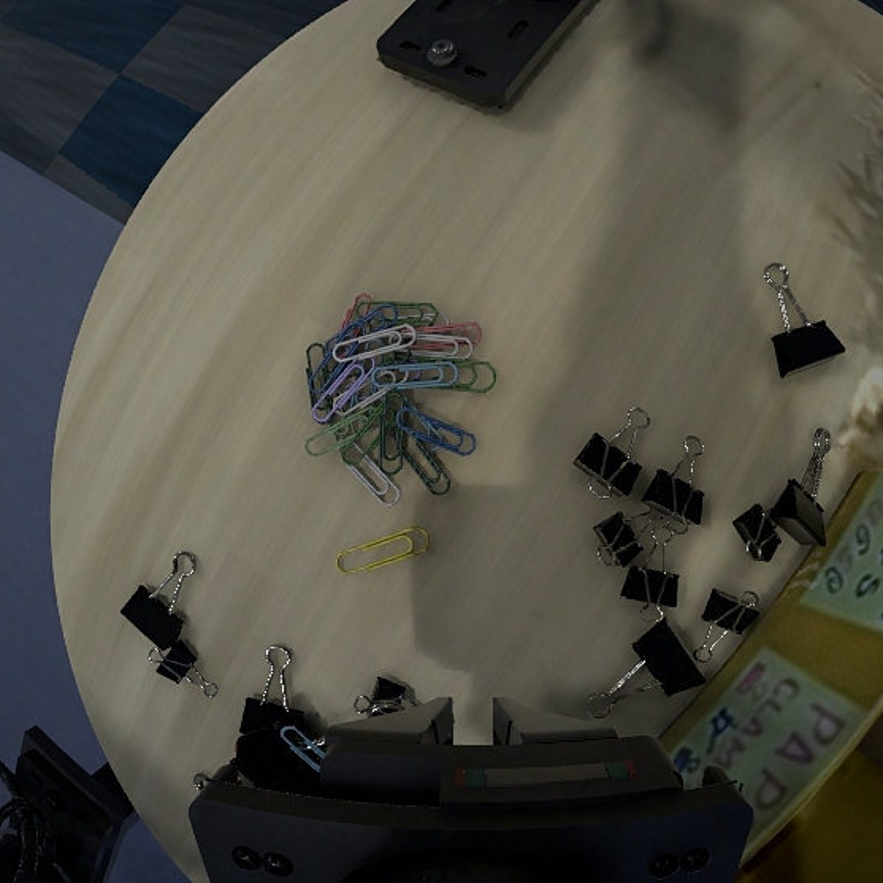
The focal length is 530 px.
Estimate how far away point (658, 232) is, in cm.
21.9
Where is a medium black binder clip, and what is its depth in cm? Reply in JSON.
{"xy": [814, 346], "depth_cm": 20.4}
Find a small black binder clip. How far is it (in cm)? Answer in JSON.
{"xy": [606, 470], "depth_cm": 20.3}
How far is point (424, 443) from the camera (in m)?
0.215
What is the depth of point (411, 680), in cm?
21.1
